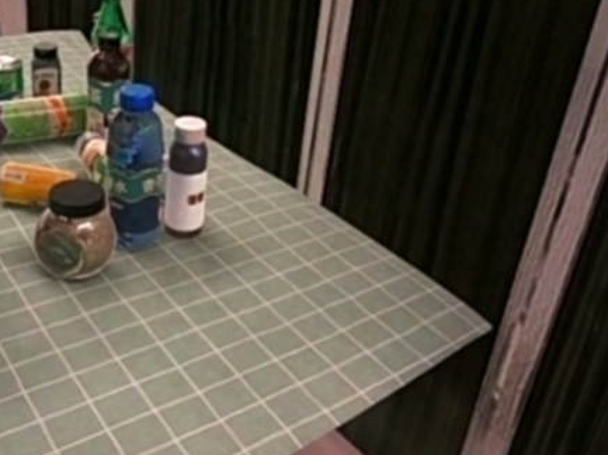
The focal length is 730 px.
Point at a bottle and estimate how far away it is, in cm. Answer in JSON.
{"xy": [183, 201], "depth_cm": 90.9}
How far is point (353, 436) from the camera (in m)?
1.563
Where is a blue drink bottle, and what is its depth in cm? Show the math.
Location: (142, 150)
Edge pixels: (106, 177), (162, 177)
Size in pixels = 162 − 106 = 56 px
Physical size ≈ 6.6 cm
Distance from the camera = focal length × physical size ÷ size in pixels = 730 × 6.6 ÷ 56 = 86.0 cm
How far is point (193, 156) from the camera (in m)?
0.883
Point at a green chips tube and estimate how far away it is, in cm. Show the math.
Location: (27, 115)
Edge pixels: (18, 99), (24, 140)
Size in pixels = √((24 − 18)² + (140 − 99)²) = 41 px
Physical size ≈ 6.1 cm
Distance from the camera = focal length × physical size ÷ size in pixels = 730 × 6.1 ÷ 41 = 108.6 cm
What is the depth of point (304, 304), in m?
0.840
